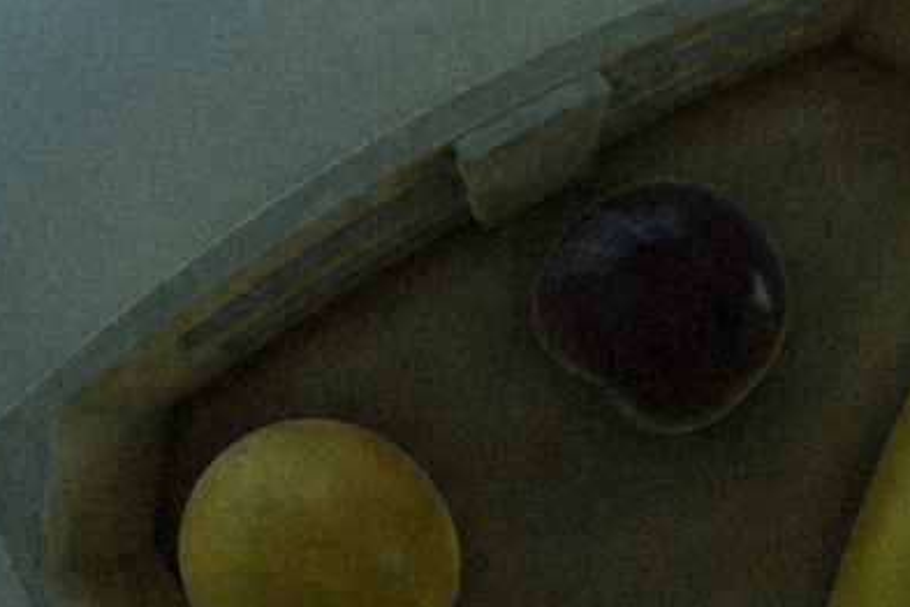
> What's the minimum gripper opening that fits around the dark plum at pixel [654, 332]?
0.047 m
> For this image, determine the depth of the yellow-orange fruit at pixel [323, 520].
0.100 m
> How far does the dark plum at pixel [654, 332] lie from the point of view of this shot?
0.106 m
